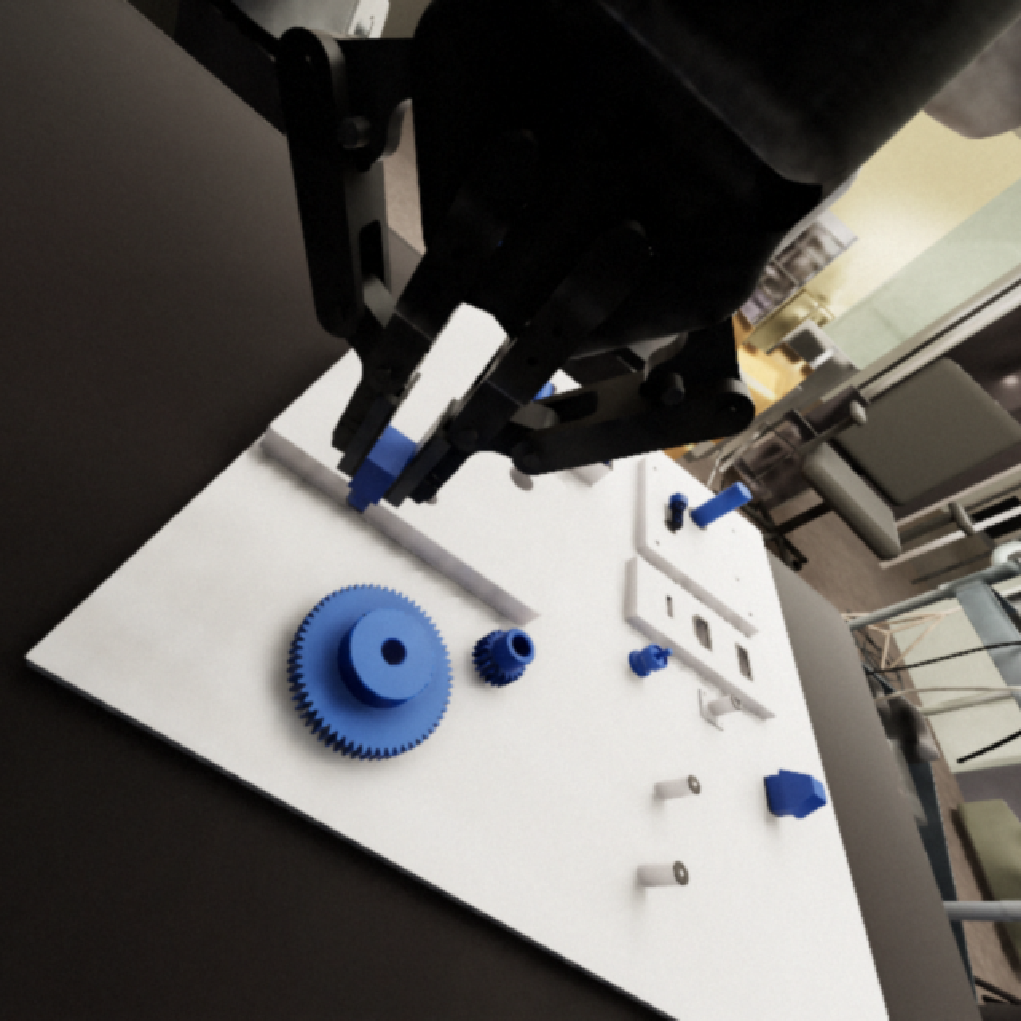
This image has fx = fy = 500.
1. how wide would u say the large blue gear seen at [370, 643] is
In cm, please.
6.1 centimeters
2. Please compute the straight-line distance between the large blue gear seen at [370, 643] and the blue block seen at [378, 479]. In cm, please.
5.7 centimeters
